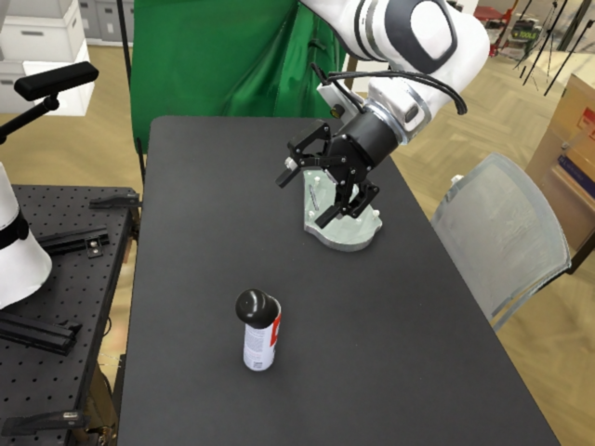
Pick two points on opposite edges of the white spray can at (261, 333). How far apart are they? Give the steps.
Real size ≈ 5.0 cm
Endpoints: (245, 331), (276, 336)
Size in the image = √((276 - 245)² + (336 - 331)²) = 31 px
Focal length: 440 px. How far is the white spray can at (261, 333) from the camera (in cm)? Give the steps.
Distance = focal length × real size / size in the image = 440 × 5.0 / 31 = 71.0 cm
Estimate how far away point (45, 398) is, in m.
0.662
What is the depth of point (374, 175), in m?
1.217
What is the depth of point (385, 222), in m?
1.073
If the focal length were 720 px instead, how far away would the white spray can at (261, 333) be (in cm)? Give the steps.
Distance = focal length × real size / size in the image = 720 × 5.0 / 31 = 116.1 cm
